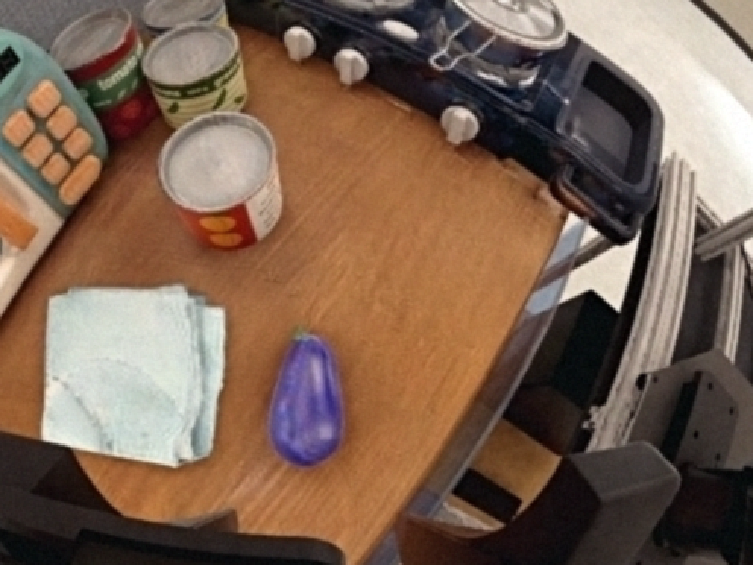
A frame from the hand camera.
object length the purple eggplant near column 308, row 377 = 7.1 cm
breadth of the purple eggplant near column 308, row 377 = 3.4 cm
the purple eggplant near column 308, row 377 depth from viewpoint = 19.6 cm
